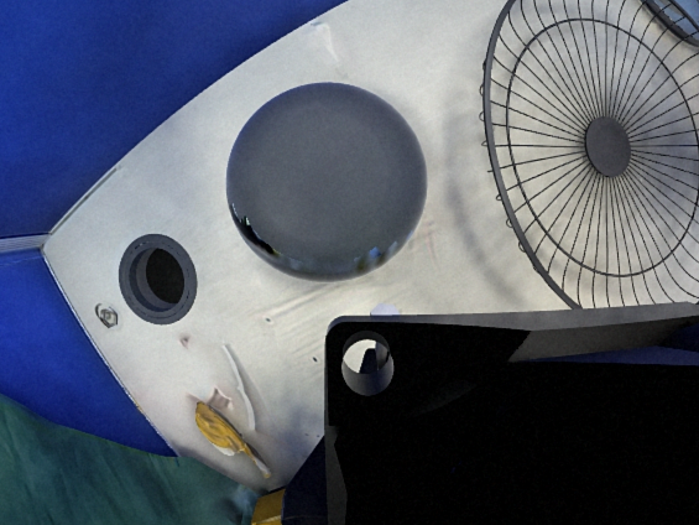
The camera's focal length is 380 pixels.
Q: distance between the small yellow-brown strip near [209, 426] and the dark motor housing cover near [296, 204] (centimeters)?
about 22.5 centimetres
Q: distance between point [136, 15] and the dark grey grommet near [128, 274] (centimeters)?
about 21.2 centimetres
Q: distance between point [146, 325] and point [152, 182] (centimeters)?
about 12.0 centimetres
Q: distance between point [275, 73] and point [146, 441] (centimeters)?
about 33.2 centimetres
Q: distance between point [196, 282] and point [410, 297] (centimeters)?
about 16.9 centimetres
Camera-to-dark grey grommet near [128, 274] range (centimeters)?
about 28.8 centimetres
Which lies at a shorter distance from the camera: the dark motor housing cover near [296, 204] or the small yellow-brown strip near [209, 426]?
the dark motor housing cover
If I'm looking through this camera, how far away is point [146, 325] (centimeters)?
about 29.4 centimetres
